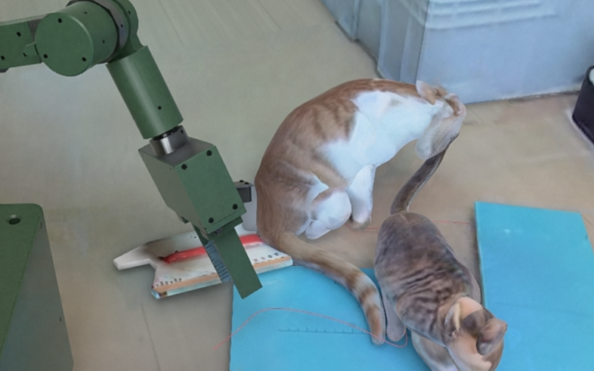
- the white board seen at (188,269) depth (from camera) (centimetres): 86.9
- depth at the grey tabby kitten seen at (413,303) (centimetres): 73.9
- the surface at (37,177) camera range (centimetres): 102.5
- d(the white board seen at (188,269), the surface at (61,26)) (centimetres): 36.2
